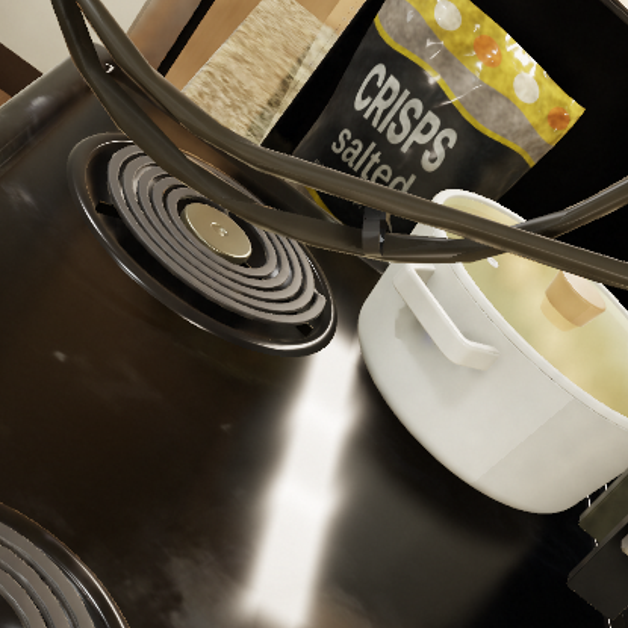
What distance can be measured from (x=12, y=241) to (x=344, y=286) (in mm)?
313

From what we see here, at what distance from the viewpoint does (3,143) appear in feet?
2.26

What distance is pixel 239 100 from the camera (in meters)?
1.21

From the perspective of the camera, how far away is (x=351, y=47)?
3.359ft

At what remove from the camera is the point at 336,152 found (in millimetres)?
970

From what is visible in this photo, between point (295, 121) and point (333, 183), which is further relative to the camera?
point (295, 121)

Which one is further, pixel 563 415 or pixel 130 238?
pixel 130 238

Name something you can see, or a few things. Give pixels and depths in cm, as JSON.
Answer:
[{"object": "white pot", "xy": [500, 453], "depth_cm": 69.2}]

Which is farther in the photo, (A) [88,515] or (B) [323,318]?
(B) [323,318]

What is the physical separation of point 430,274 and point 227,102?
1.811 feet

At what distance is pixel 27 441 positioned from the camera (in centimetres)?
51.5

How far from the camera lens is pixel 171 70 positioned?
5.742 ft

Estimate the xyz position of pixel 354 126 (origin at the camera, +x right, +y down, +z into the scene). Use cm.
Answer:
(3.7, -16.8, 95.9)

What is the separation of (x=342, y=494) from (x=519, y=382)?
0.13 m

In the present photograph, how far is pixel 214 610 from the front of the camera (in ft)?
1.66

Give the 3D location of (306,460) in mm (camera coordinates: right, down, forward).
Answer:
(-5, 91, 649)

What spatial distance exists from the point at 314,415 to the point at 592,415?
7.12 inches

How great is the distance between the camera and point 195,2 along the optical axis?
1.74 m
